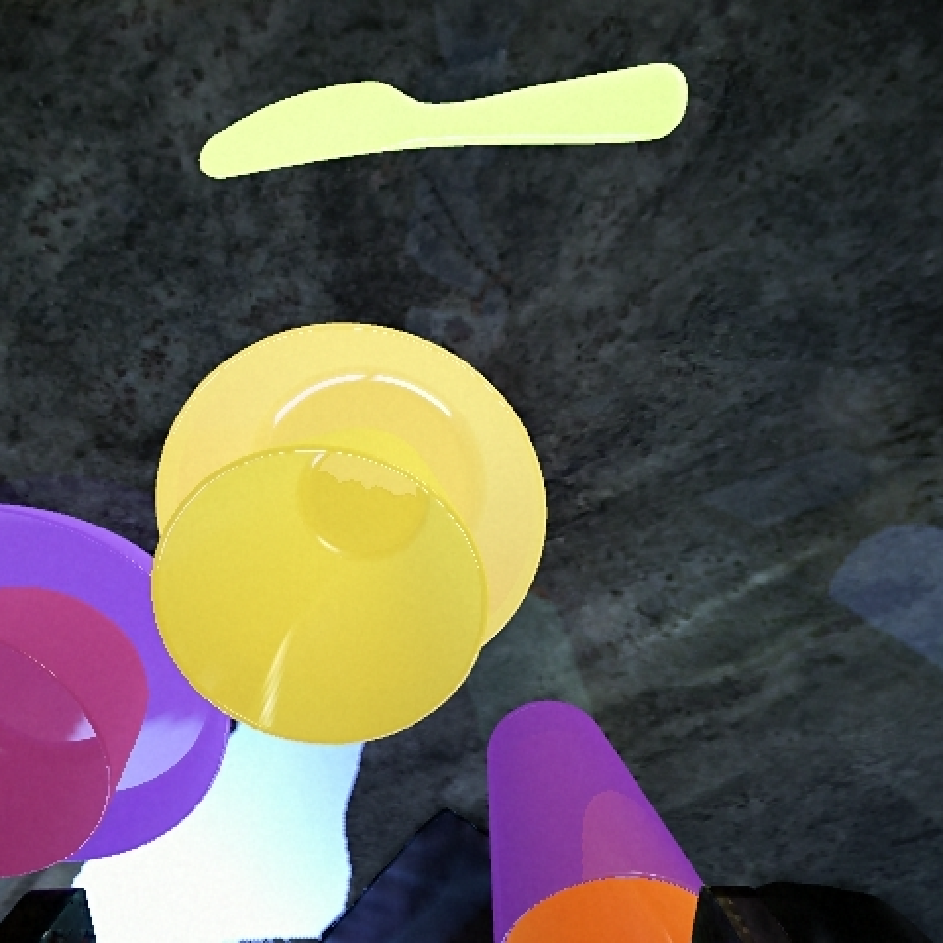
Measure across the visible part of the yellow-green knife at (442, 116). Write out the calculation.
True size ~ 16.6 cm
Opposite edges: (214, 137), (687, 95)
Apparent size = sqrt((687 - 214)**2 + (137 - 95)**2) = 475 px
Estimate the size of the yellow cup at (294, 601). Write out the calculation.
True size ~ 7.6 cm
Opposite edges: (165, 645), (475, 542)
Apparent size = sqrt((475 - 165)**2 + (645 - 542)**2) = 327 px
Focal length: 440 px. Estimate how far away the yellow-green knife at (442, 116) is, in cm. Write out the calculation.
Distance = focal length * true size / apparent size = 440 * 16.6 / 475 = 15.4 cm
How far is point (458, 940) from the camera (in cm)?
25.3
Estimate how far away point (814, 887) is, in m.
0.246
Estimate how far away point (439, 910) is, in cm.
24.9
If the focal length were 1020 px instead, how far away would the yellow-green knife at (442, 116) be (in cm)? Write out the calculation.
Distance = focal length * true size / apparent size = 1020 * 16.6 / 475 = 35.6 cm
